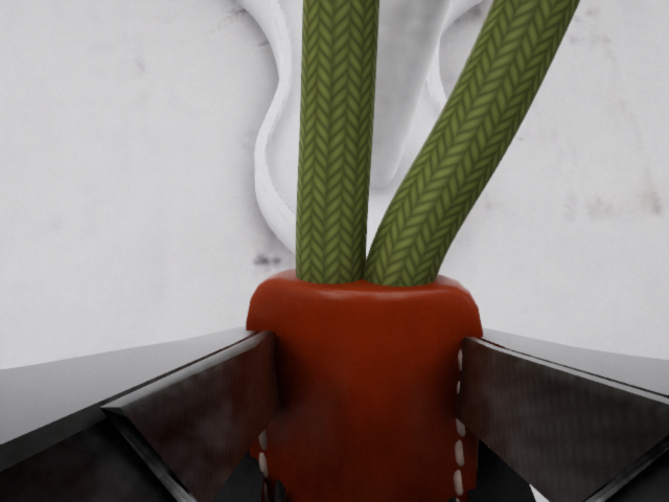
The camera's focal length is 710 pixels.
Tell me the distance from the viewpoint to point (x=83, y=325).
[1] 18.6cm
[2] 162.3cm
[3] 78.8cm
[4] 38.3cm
1

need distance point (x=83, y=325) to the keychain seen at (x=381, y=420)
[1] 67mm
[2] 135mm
2

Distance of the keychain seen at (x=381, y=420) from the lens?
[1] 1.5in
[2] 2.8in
2

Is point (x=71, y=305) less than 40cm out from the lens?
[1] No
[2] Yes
2

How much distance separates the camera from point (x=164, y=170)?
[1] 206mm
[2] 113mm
1

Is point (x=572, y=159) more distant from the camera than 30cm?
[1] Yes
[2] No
2

